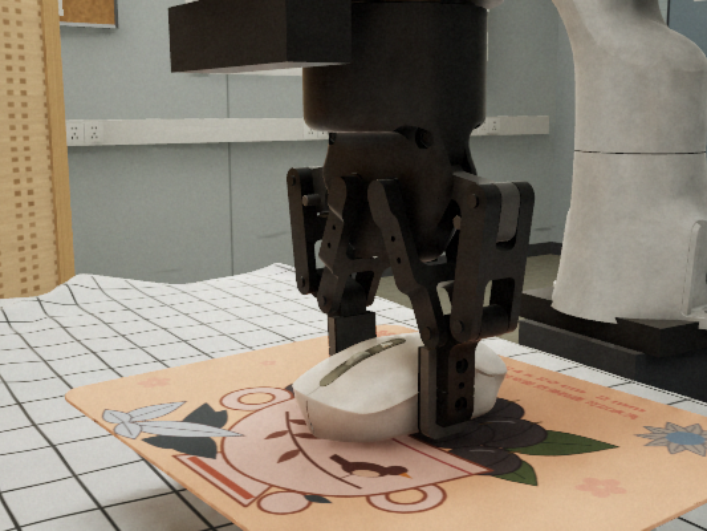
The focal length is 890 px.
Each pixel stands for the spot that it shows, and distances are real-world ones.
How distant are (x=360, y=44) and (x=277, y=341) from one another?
45.2 centimetres

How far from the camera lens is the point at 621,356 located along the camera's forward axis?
72.3cm

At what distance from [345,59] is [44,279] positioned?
3.921 feet

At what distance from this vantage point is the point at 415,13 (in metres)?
0.32

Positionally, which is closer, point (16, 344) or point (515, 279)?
point (515, 279)

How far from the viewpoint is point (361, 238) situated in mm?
376

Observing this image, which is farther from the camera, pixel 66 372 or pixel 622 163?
pixel 622 163

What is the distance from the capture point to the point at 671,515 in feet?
0.96

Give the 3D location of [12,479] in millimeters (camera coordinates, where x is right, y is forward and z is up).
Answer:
(-180, 474, -113)

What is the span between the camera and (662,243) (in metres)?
0.73

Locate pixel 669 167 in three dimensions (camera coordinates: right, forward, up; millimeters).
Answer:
(258, 724, 80)

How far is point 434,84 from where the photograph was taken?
0.33 meters

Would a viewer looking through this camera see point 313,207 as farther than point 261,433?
Yes

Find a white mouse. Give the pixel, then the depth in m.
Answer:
[382,393], 0.352 m

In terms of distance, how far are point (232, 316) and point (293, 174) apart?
1.466ft

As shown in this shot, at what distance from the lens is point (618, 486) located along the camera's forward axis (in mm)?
314

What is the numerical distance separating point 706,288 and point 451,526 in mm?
537

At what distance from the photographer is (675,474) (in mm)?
323
